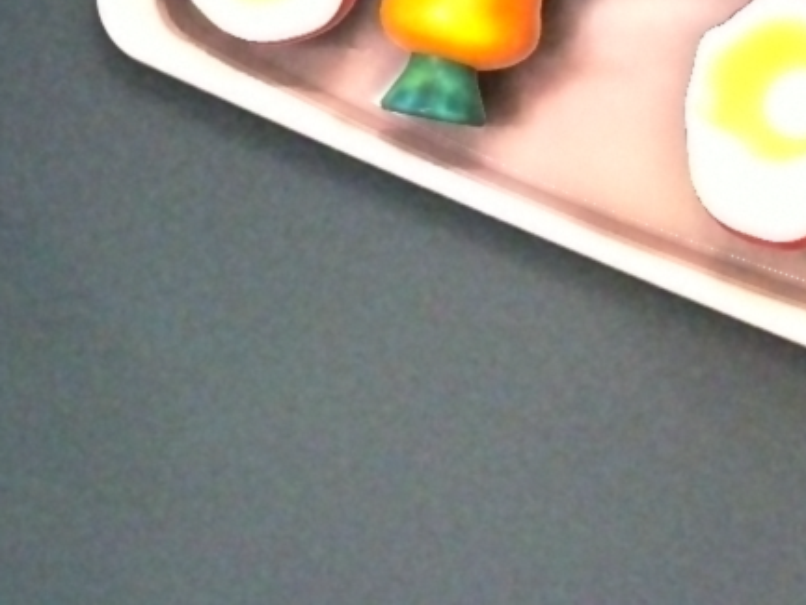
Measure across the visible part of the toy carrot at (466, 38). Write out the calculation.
Real size ~ 3.3 cm
Endpoints: (381, 22), (532, 51)
Apparent size = sqrt((532 - 381)**2 + (51 - 22)**2) = 154 px
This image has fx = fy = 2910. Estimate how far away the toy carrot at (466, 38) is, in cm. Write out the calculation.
Distance from the camera = focal length * real size / apparent size = 2910 * 3.3 / 154 = 62.4 cm
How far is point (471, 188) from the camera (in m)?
0.62
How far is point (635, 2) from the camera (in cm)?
64.2
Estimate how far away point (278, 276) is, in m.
0.64
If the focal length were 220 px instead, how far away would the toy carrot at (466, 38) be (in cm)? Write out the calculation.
Distance from the camera = focal length * real size / apparent size = 220 * 3.3 / 154 = 4.7 cm
